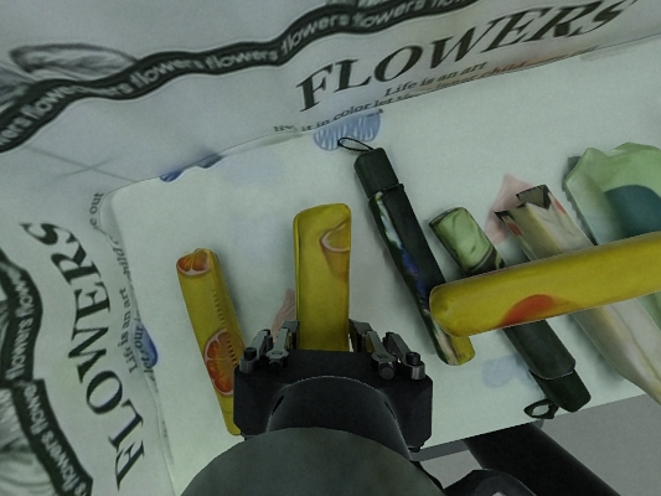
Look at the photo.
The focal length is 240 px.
- Is the yellow sleeve at <321, 325> or the black umbrella at <373, 174> the nearer one? Tell me briefly.
- I'd say the yellow sleeve.
- What distance is pixel <618, 194> from the camera at? Tell me briefly.
- It's roughly 28.8 cm from the lens.
- What's the depth of pixel <232, 234> in this frame? Tell me briefly.
- Depth: 29.7 cm.
- Report the point-to-point distance between the yellow sleeve at <321, 325> and the black umbrella at <373, 174>. Tell me briefly.
- About 17.3 cm apart.
- Estimate depth: pixel <625, 104>. Tell me briefly.
- Estimated at 32.6 cm.
- How far away from the viewer does pixel <306, 254> sit? Tell me briefly.
- About 19.9 cm.
- What depth does the camera see pixel <329, 200> at? Tell me briefly.
- 30.5 cm or so.
